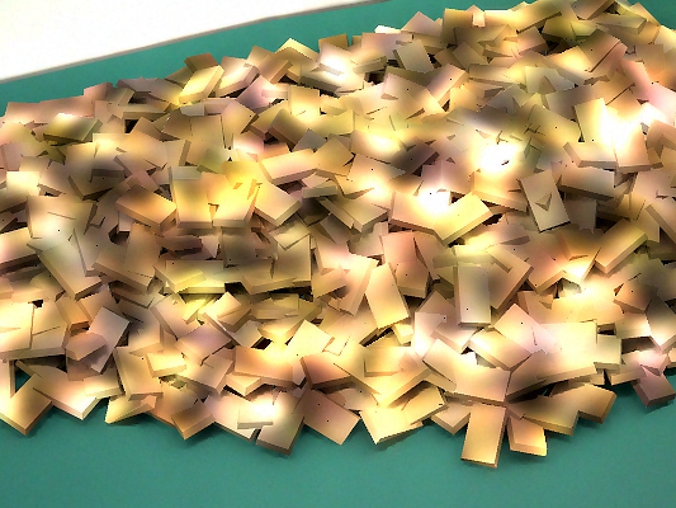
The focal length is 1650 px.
deeper of the spot at pixel x=667, y=324 and the spot at pixel x=351, y=13 - The spot at pixel x=351, y=13
deeper of the spot at pixel x=280, y=310 and the spot at pixel x=261, y=57 - The spot at pixel x=261, y=57
the spot at pixel x=594, y=136 depth (from camera) - 316 mm
line length the spot at pixel x=280, y=310 to the spot at pixel x=667, y=324 - 70 mm
depth of the spot at pixel x=372, y=64 - 334 mm
